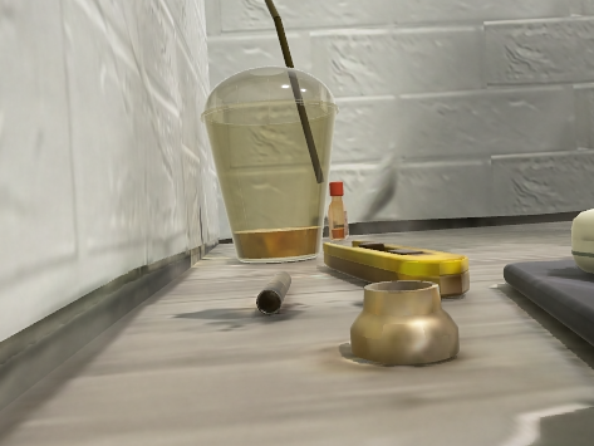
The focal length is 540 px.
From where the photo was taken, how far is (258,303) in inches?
6.99

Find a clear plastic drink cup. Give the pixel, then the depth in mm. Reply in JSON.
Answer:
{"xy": [284, 145], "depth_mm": 337}

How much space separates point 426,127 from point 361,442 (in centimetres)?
57.2

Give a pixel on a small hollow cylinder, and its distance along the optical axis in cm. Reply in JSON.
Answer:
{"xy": [264, 303], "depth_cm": 18.8}

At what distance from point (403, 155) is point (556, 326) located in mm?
488

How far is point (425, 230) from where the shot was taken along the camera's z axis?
0.626m

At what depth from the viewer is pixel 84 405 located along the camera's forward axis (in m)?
0.102

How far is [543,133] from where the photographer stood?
0.622 meters

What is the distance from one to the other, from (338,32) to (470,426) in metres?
0.582

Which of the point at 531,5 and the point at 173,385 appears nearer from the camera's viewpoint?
the point at 173,385

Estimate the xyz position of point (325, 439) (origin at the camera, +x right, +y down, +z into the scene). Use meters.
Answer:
(0.004, 0.033, 0.081)

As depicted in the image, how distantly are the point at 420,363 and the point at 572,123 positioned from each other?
0.603 m

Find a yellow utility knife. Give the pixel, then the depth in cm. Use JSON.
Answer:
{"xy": [369, 269], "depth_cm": 22.9}

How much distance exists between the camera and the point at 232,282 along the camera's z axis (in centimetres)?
27.1

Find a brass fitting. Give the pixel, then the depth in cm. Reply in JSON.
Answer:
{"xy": [425, 337], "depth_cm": 11.4}

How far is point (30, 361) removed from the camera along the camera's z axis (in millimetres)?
116

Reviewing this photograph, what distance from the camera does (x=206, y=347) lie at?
141 mm

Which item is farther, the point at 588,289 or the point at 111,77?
the point at 111,77

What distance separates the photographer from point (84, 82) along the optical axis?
15.4cm

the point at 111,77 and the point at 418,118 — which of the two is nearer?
the point at 111,77

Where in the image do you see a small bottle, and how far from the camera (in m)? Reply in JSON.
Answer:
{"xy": [337, 226], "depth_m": 0.535}

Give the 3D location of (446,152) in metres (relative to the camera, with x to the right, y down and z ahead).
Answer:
(0.171, -0.081, 0.618)
